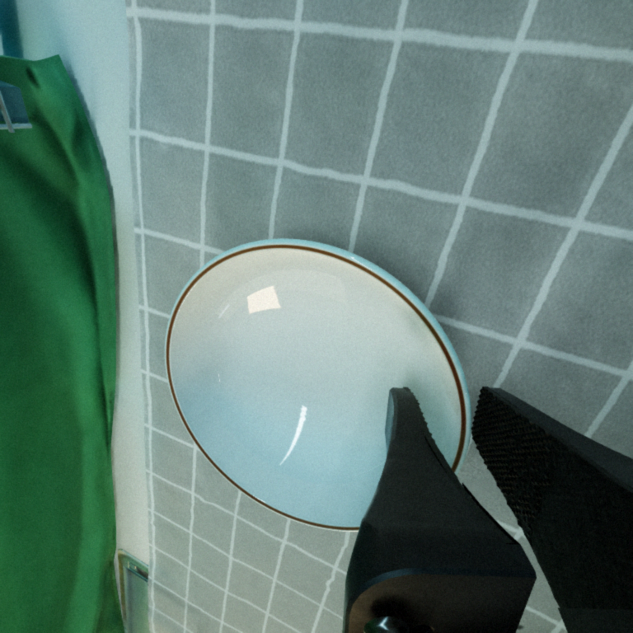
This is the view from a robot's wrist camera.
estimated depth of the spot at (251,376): 6.8 inches
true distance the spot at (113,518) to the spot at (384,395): 11.8 inches
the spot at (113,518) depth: 11.7 inches
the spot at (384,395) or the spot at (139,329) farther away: The spot at (139,329)
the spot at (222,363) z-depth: 6.6 inches
